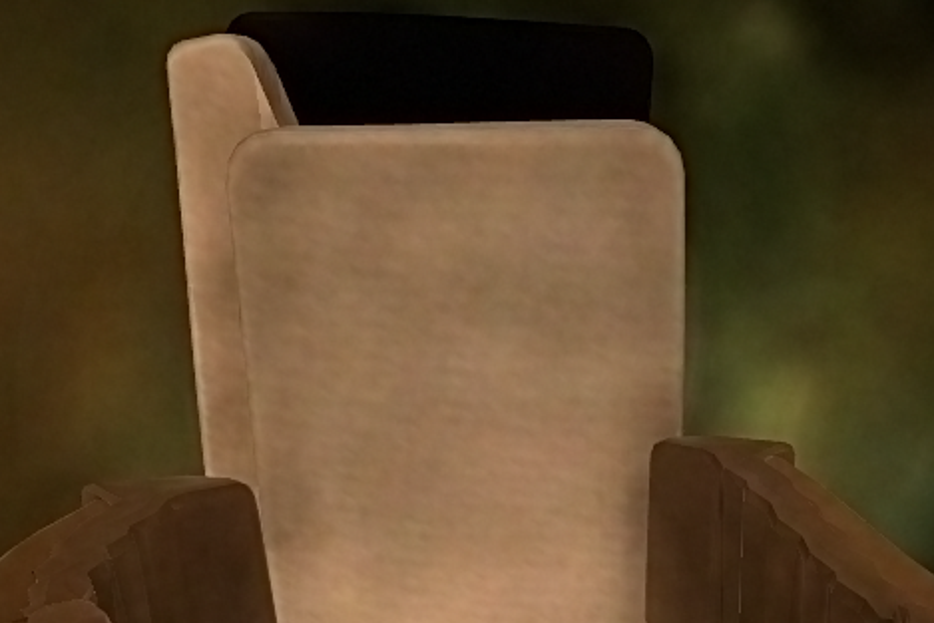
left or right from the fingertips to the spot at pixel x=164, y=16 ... Left.
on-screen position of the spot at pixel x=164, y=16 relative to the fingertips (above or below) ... Above.
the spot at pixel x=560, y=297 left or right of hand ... Right.
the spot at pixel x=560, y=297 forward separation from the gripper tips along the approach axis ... 1.1 centimetres.
